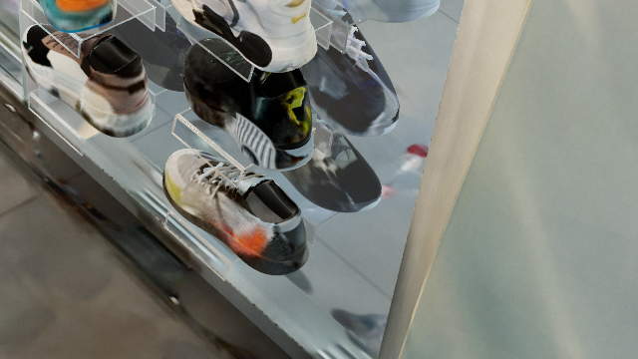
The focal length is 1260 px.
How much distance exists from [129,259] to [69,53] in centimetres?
33.5

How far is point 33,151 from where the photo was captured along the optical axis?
2.019 m

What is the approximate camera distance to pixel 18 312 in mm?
1784

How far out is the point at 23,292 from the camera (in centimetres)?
181.1

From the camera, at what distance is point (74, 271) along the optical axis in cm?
185.0

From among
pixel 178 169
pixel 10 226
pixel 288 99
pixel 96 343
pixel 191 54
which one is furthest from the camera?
pixel 10 226

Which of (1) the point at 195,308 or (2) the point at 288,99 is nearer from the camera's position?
(2) the point at 288,99

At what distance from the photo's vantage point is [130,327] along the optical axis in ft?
5.866

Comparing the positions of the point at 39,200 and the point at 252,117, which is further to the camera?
the point at 39,200

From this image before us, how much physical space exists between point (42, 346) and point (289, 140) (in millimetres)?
540

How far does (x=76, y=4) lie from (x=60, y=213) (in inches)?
17.64

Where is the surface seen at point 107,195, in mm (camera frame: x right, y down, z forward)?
(-330, 26, 1967)

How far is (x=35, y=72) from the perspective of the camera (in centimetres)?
177.7

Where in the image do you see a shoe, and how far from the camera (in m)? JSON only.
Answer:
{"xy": [245, 221], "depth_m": 1.559}

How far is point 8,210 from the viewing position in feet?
6.301

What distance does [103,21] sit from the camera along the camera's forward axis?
1613 millimetres

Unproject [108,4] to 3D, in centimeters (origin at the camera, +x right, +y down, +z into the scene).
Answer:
(-26.8, -22.2, 160.2)

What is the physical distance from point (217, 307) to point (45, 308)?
245 millimetres
